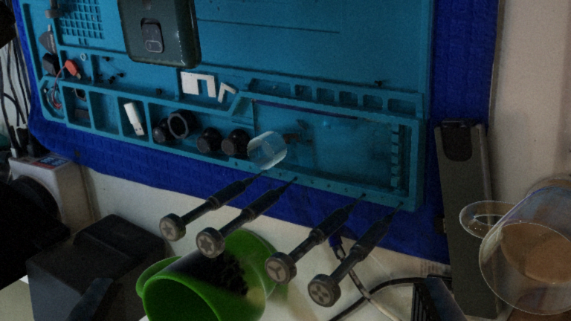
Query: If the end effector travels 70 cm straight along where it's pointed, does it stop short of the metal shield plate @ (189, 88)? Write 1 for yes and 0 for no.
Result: 0
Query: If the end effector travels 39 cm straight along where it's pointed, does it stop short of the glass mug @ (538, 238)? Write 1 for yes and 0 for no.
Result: 0
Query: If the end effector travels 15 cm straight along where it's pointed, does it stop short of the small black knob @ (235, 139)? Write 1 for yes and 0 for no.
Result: 1
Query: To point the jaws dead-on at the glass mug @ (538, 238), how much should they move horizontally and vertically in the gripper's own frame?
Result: 15.3 cm right, 6.8 cm down
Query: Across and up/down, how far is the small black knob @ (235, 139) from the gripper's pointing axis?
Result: 3.8 cm left, 5.5 cm down
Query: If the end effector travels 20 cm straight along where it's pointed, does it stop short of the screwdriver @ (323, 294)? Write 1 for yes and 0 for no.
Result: 0
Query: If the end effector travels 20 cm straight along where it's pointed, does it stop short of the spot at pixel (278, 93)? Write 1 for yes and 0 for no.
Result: 1
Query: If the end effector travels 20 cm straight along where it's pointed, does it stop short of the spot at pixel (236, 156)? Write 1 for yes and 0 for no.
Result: 1
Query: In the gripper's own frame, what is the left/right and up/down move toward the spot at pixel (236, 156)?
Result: 3.7 cm left, 7.1 cm down
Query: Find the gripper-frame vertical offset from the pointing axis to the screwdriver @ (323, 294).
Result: 9.9 cm down
